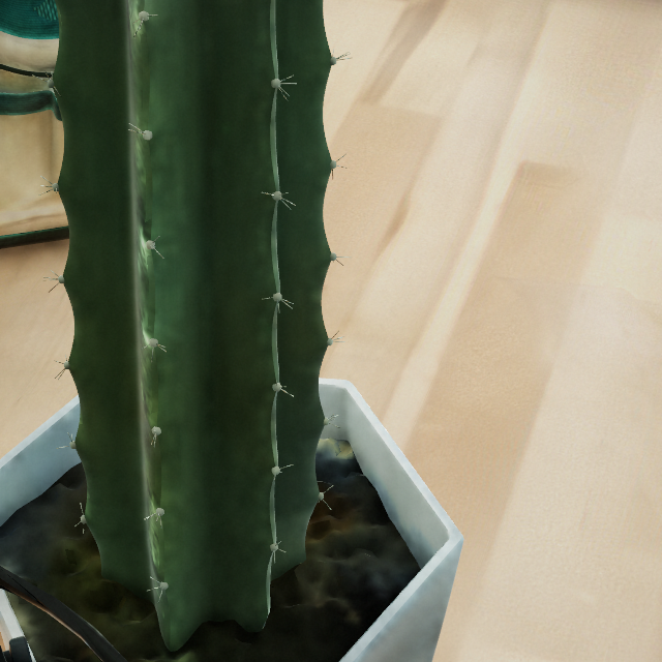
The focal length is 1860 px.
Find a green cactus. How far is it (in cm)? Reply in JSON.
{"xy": [152, 202], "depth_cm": 43.8}
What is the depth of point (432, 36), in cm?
101.4
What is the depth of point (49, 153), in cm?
81.6
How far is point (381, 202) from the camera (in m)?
0.90
